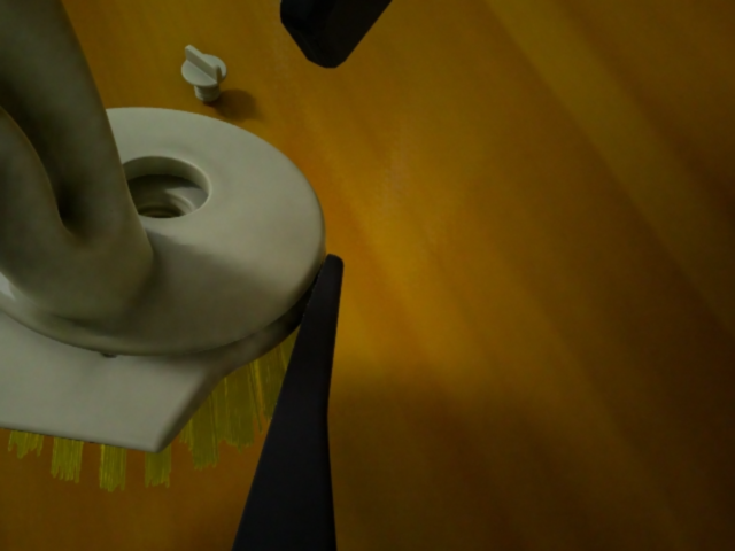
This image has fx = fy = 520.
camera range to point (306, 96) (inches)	10.5
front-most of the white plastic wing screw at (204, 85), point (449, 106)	white plastic wing screw at (204, 85)
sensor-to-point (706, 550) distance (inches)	7.9
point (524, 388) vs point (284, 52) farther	point (284, 52)
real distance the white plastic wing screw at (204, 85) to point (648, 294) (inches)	9.0
